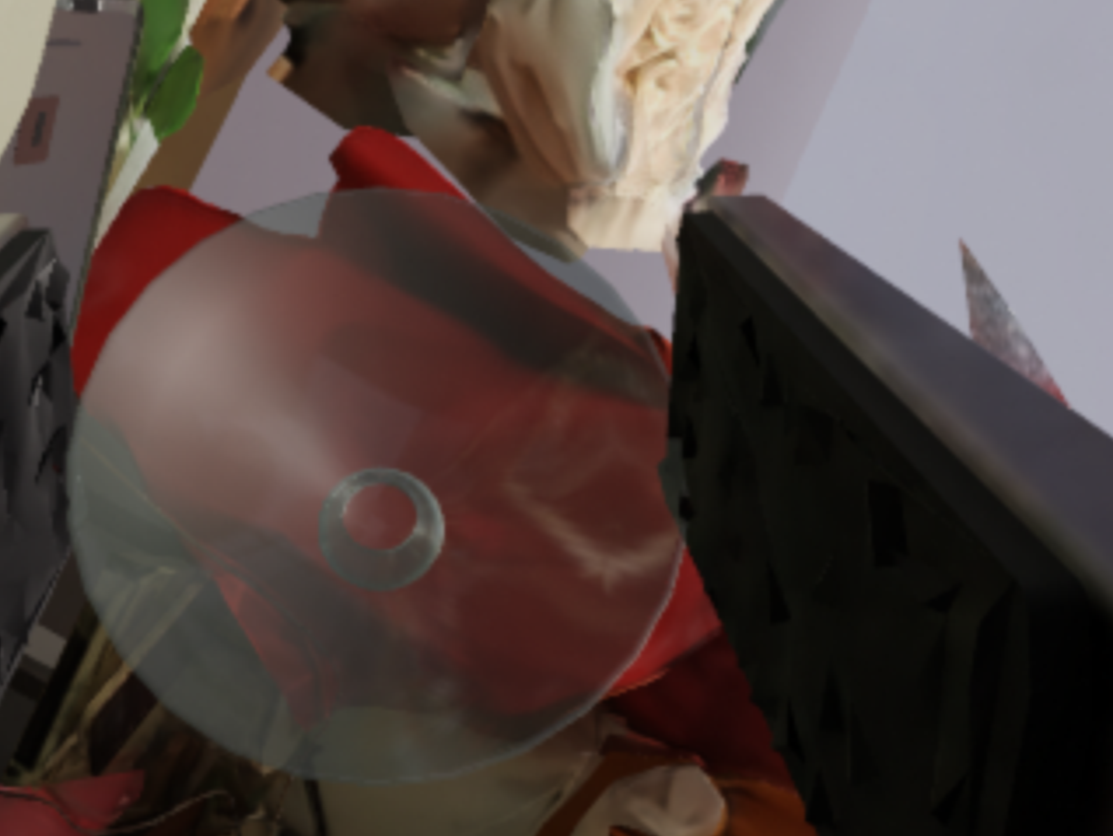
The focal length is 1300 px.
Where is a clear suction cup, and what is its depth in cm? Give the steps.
Position in the image: (264, 484)
Opposite edges: (67, 486), (685, 486)
Size in the image = 685 - 67 = 618 px
Real size ≈ 4.2 cm
Depth = focal length · real size / size in the image = 1300 · 4.2 / 618 = 8.8 cm
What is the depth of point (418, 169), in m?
0.959
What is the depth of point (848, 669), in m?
0.056
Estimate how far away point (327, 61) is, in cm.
132.3
